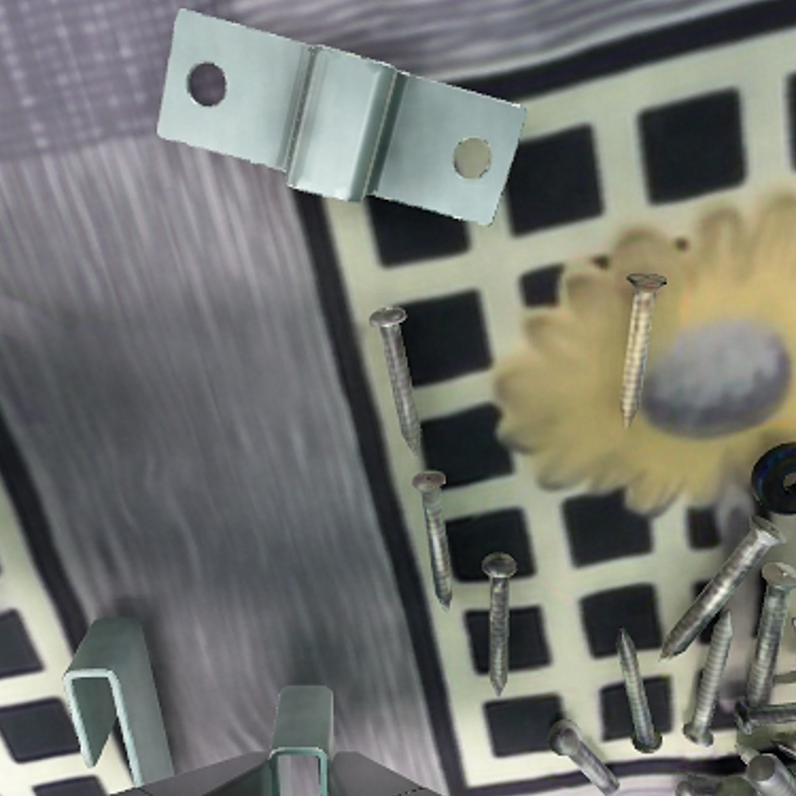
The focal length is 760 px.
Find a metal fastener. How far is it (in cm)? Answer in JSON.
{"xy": [652, 743], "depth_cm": 13.6}
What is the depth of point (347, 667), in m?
0.136
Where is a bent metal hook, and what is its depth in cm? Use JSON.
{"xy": [315, 720], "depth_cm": 11.8}
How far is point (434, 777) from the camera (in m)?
0.145
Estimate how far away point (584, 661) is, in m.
0.135
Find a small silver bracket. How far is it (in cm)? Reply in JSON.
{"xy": [327, 151], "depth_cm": 9.2}
